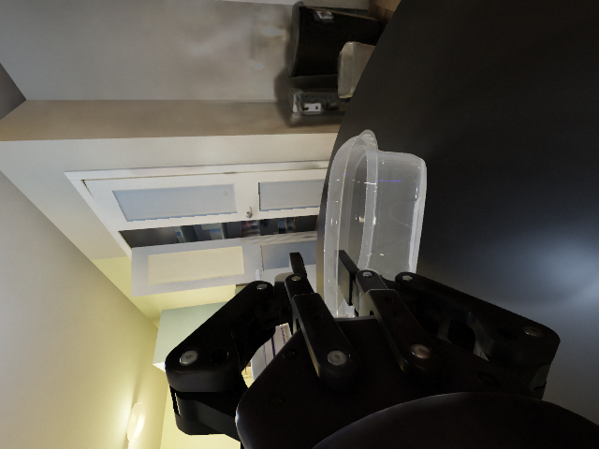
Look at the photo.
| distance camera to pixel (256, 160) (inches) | 68.1 |
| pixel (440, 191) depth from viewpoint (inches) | 9.5 |
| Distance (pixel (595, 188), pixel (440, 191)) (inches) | 4.1 |
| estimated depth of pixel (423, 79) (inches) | 9.8 |
